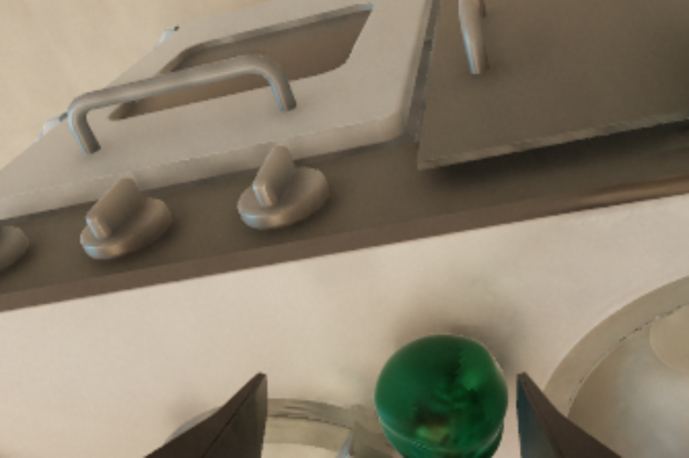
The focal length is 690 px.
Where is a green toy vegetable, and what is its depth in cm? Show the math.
Position in the image: (424, 420)
Endpoints: (374, 404), (507, 404)
Apparent span = 507 - 374 = 133 px
True span ≈ 4.2 cm
Depth = focal length * true span / apparent span = 690 * 4.2 / 133 = 21.8 cm
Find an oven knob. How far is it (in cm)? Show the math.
Position in the image: (124, 212)
Endpoints: (90, 256), (150, 197)
Apparent span = sqrt((150 - 90)^2 + (256 - 197)^2) = 84 px
True span ≈ 3.6 cm
Depth = focal length * true span / apparent span = 690 * 3.6 / 84 = 29.6 cm
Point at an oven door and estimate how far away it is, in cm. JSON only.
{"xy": [212, 101], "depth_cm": 39.0}
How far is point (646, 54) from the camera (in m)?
0.290
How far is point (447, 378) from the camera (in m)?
0.207
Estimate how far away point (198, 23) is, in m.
0.607
